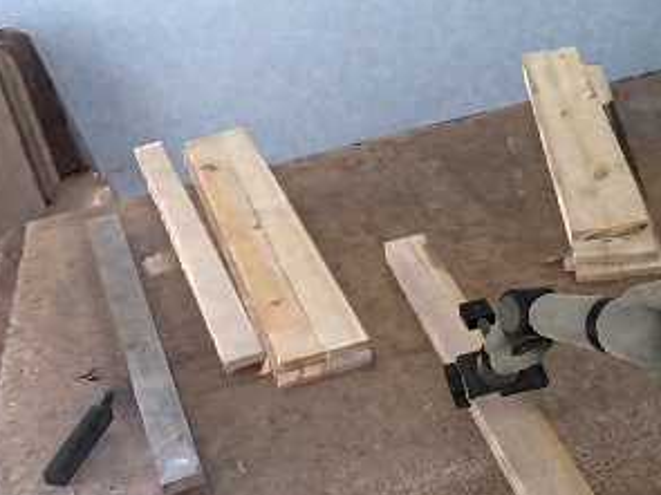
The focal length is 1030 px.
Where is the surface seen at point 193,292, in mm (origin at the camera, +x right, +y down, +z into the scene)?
(-260, 85, 1940)

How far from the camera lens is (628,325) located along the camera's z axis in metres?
1.09

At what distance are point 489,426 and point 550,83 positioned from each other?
1237mm

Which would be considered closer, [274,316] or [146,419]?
[146,419]

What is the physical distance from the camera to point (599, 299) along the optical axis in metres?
1.18

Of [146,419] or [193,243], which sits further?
[193,243]

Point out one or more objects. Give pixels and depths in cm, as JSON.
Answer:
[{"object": "long grey bar", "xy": [131, 296], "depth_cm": 192.1}, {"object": "narrow board", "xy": [211, 285], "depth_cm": 191.7}]

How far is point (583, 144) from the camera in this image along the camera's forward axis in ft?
7.01

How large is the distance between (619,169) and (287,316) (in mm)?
724

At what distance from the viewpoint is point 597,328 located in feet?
3.76

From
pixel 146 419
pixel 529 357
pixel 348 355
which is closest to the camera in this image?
pixel 529 357

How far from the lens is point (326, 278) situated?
187.0 cm

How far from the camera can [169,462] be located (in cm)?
145.9

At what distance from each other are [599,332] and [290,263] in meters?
0.89

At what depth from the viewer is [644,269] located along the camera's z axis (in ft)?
5.87

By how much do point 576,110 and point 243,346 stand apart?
100.9 centimetres

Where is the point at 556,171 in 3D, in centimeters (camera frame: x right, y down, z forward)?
(44.3, -15.0, 204.9)

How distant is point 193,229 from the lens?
7.022ft
